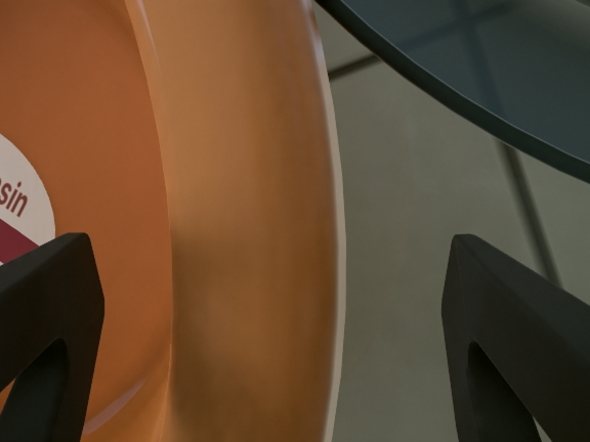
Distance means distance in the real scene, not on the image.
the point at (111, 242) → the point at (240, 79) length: 145 millimetres
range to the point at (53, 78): 213 millimetres
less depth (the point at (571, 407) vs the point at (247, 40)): the point at (571, 407)
